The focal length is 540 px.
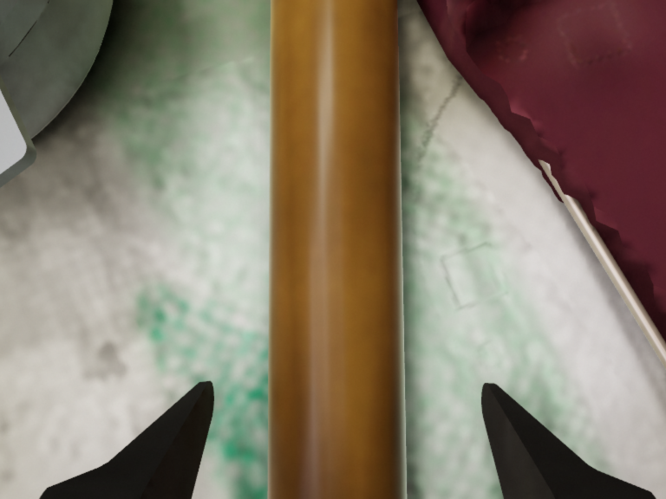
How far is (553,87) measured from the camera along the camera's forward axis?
11.2cm

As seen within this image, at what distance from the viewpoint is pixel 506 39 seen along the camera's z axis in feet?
0.373

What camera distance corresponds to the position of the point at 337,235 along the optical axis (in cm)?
9.4

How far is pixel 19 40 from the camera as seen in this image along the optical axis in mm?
89

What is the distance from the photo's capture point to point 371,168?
0.319ft

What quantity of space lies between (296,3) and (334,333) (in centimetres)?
6.3

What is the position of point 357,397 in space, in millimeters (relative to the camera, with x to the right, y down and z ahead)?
(4, 25, 90)

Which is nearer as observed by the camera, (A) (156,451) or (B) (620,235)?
(A) (156,451)

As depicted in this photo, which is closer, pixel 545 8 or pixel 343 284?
pixel 343 284

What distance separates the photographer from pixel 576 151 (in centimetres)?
11.1

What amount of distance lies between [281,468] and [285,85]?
0.069 metres

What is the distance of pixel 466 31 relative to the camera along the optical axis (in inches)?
4.38

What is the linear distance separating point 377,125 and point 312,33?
0.068ft

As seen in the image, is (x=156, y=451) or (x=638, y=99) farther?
(x=638, y=99)

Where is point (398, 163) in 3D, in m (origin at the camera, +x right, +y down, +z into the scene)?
(0.013, -0.017, 0.104)

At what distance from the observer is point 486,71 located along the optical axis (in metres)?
0.113

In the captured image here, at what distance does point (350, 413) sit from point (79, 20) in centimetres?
9.3

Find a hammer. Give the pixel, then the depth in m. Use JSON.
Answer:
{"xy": [316, 260], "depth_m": 0.093}
